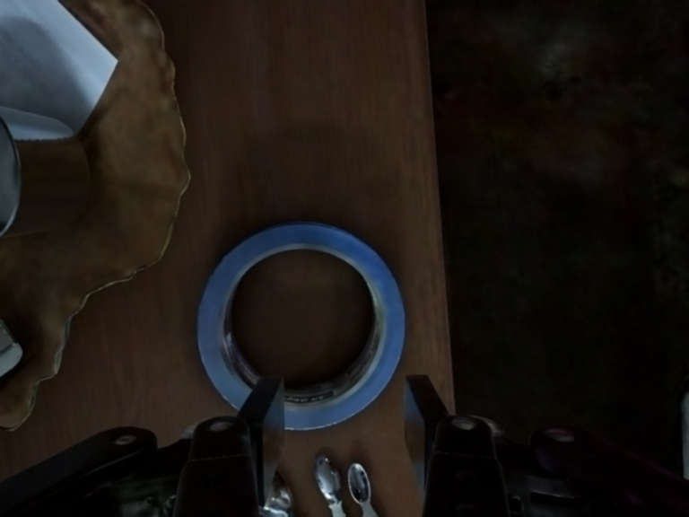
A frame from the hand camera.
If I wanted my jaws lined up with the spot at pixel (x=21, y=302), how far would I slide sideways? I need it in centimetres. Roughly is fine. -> 14 cm to the left
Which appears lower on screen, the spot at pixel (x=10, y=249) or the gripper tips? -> the gripper tips
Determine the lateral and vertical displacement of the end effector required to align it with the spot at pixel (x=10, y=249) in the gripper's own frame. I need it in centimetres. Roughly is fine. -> 15 cm to the left, then 5 cm up
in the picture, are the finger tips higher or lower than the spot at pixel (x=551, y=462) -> higher
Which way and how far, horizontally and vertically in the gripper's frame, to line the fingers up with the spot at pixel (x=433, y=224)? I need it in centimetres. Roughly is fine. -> 5 cm to the right, then 6 cm up
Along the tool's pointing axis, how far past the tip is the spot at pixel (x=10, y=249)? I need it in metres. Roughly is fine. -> 0.06 m
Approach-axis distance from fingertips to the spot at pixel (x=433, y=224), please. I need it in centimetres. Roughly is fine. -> 9 cm
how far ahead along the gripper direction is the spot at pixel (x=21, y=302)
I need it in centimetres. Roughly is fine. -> 5 cm
